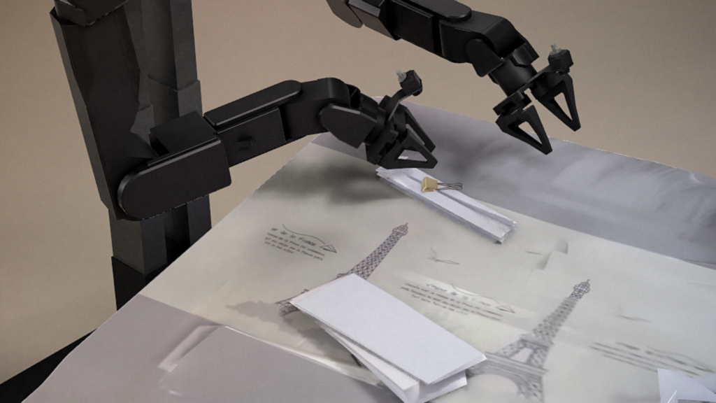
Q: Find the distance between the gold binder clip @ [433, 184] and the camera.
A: 3.71 m
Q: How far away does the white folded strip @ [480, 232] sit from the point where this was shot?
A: 3.64 m
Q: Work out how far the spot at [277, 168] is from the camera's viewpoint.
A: 5.16 m
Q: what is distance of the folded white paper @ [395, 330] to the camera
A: 3.38 m
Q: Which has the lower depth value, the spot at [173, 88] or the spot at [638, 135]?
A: the spot at [173, 88]
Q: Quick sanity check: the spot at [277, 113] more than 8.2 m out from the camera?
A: no
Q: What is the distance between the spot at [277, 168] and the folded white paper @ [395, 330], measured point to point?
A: 1.81 m
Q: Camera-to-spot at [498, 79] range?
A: 3.65 m
